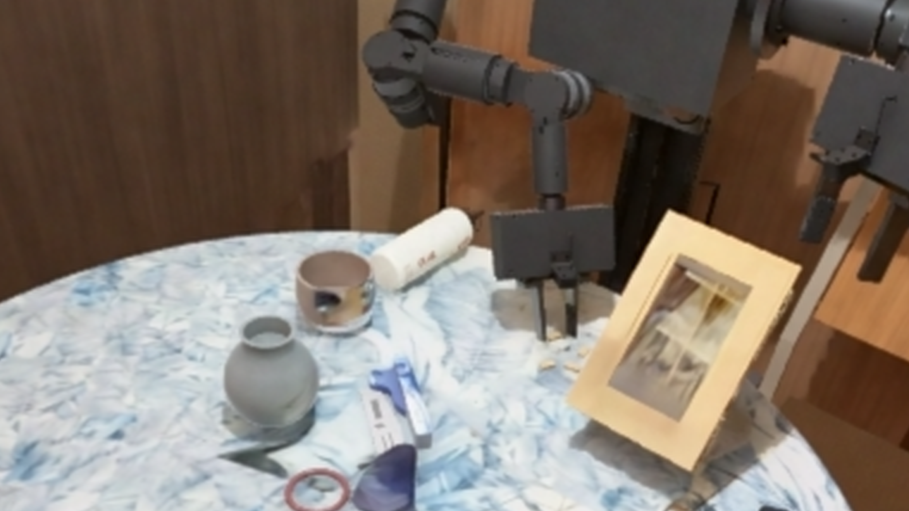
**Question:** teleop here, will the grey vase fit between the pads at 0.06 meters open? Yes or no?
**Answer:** No.

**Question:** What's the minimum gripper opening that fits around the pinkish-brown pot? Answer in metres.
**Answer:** Approximately 0.10 meters.

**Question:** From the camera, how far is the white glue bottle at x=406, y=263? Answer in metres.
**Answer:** Approximately 1.22 meters.

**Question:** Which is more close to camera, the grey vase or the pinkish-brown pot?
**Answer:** The grey vase.

